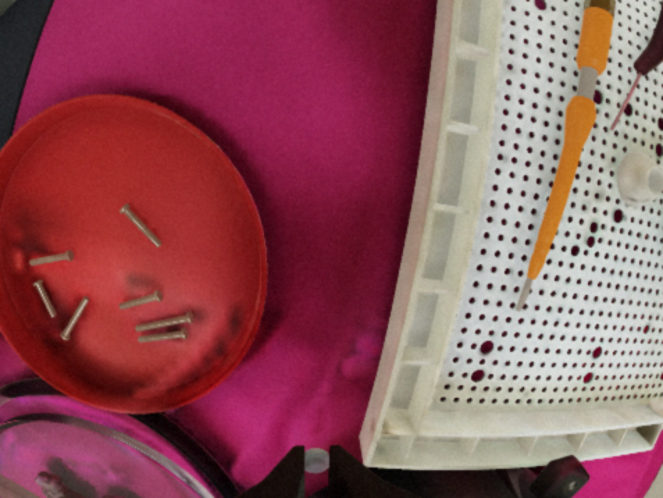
* **depth reading for the white perforated plastic panel at [483, 28]:** 4.6 inches
* **depth to the point at [205, 223]:** 5.0 inches
* **dist the white perforated plastic panel at [483, 28] to the red lid at [185, 188]:** 4.3 inches
* **the red lid at [185, 188] distance to camera:** 4.9 inches
* **the point at [131, 110] depth value:** 4.6 inches
* **distance the point at [131, 110] to the point at [652, 263]:** 8.1 inches
